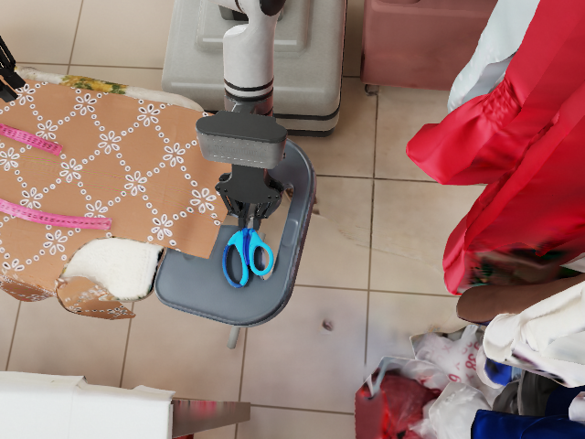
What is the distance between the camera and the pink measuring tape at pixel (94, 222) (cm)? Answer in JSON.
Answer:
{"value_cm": 83.7}
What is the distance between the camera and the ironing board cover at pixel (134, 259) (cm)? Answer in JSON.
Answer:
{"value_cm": 81.7}
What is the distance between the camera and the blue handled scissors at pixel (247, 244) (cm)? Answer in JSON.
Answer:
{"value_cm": 81.3}
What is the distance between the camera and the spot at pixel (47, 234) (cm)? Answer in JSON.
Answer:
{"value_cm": 84.3}
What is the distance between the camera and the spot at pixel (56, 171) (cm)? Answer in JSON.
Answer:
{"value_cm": 87.0}
